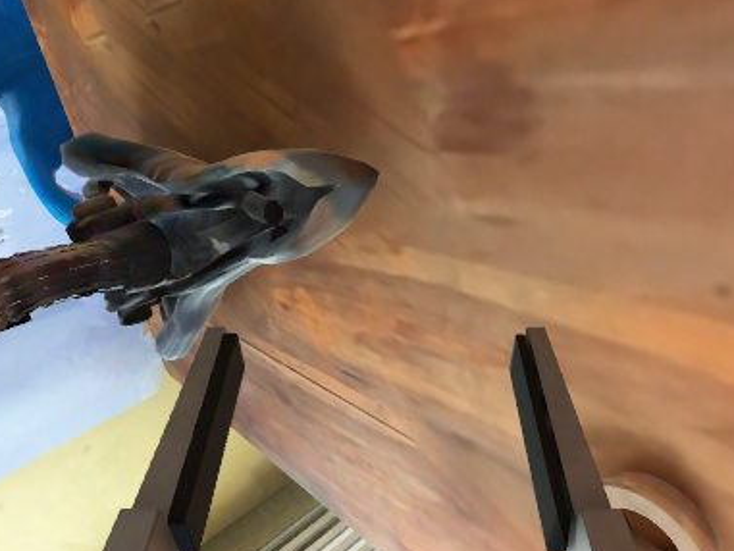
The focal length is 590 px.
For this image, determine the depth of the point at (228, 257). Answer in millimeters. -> 241 mm
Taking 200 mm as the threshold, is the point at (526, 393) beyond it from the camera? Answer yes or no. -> No
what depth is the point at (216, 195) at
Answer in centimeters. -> 23.9 cm
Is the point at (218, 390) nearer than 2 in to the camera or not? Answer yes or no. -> No
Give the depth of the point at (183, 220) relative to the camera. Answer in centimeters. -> 30.7 cm
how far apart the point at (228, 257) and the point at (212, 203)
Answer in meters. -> 0.023 m
